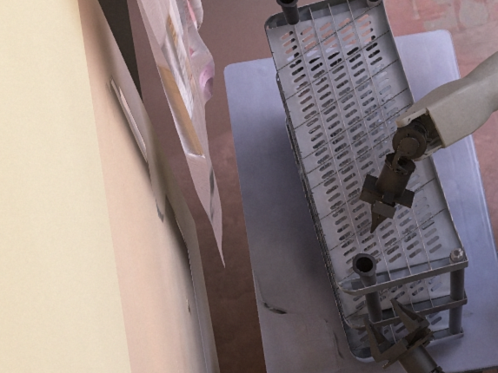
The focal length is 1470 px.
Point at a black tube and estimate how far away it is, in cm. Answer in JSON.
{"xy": [367, 267], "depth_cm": 288.4}
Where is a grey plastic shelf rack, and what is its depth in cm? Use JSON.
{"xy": [315, 16], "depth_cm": 317.9}
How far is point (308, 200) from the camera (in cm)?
352.6
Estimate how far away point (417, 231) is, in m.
2.957
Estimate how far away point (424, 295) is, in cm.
316.1
